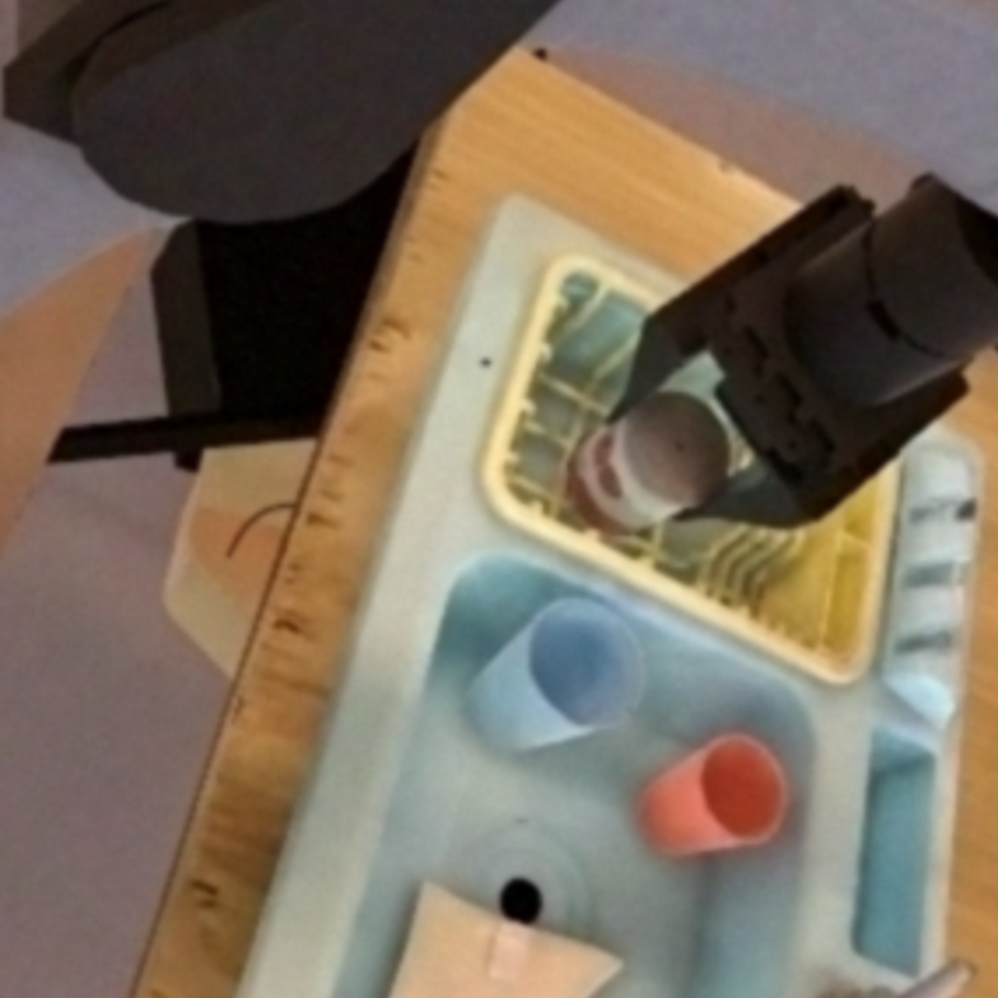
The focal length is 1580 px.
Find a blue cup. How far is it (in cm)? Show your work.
Location: (569, 670)
Endpoints: (497, 749), (623, 623)
Span in pixels = √((623 − 497)² + (749 − 623)²) = 178 px
Physical span ≈ 7.2 cm
Depth = focal length × physical span ÷ span in pixels = 1580 × 7.2 ÷ 178 = 63.9 cm
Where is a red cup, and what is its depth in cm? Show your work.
Location: (716, 782)
Endpoints: (656, 846), (776, 764)
Span in pixels = √((776 − 656)² + (846 − 764)²) = 145 px
Physical span ≈ 5.9 cm
Depth = focal length × physical span ÷ span in pixels = 1580 × 5.9 ÷ 145 = 64.3 cm
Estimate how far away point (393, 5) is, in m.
0.28
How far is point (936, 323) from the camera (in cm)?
49.4
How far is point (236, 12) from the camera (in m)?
0.28
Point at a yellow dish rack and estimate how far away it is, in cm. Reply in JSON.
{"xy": [817, 569], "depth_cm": 66.8}
